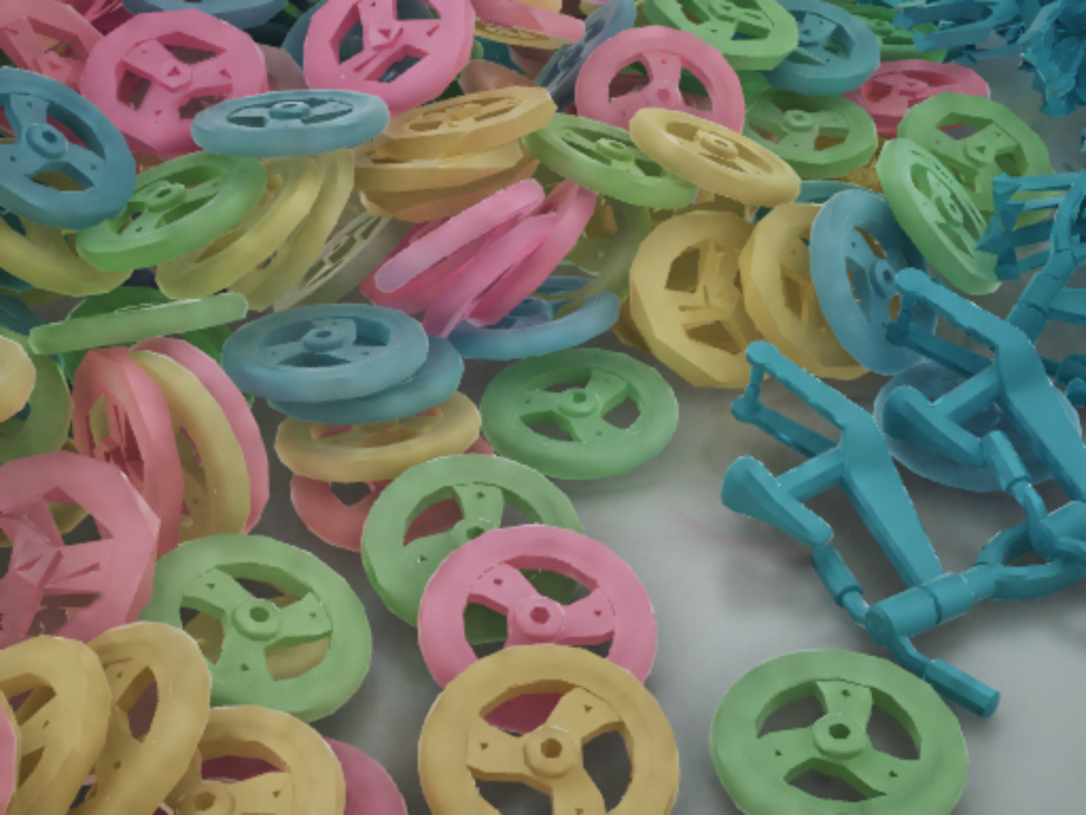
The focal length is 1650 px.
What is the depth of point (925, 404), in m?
0.235
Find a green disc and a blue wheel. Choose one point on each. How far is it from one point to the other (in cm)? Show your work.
Green disc: pixel (754, 692), depth ≈ 20.3 cm
Blue wheel: pixel (323, 124), depth ≈ 24.4 cm
Offset in the image plane ≈ 9.7 cm
Depth offset = 24.4 − 20.3 = 4.1 cm
Distance = √(offset in the image plane² + depth offset²) = √(9.7² + 4.1²) = 10.5 cm
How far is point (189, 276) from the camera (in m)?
0.242
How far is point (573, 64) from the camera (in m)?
0.309
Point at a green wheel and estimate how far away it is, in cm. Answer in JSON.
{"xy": [601, 453], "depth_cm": 24.2}
